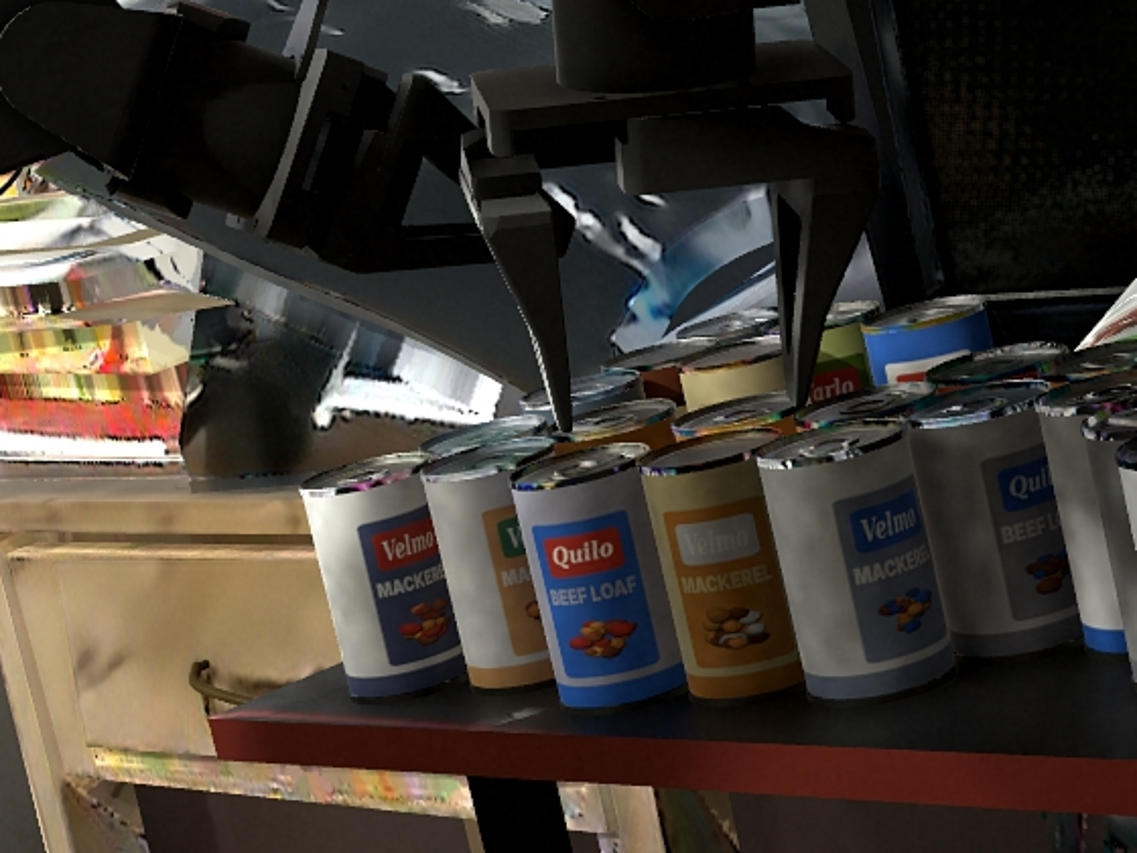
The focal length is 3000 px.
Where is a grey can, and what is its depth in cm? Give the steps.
Pixel: (851, 510)
Edge pixels: (827, 424), (886, 702)
Apparent size = √((886 - 827)² + (702 - 424)²) = 284 px
Real size ≈ 10.2 cm
Distance from the camera = focal length × real size / apparent size = 3000 × 10.2 / 284 = 107.7 cm
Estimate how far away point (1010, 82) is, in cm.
124.0
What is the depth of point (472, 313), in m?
1.45
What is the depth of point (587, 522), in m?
1.07
